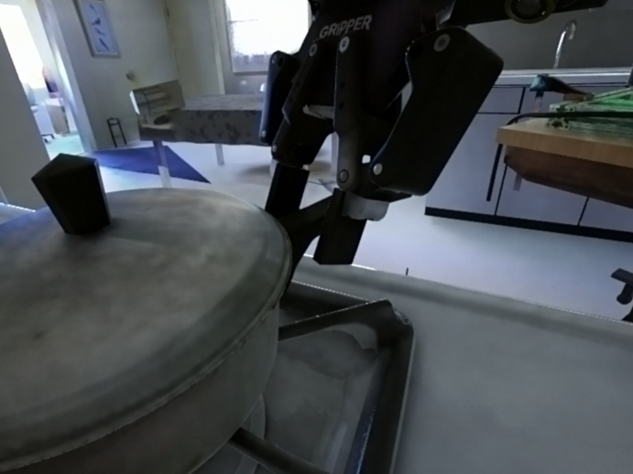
lens-to-surface at (459, 370) distance: 7.8 inches
distance camera to the surface at (192, 298): 4.1 inches
depth diff the surface at (606, 298) - the surface at (374, 306): 56.8 inches
measured depth of the surface at (570, 102): 23.2 inches
measured depth of the surface at (241, 256): 5.0 inches
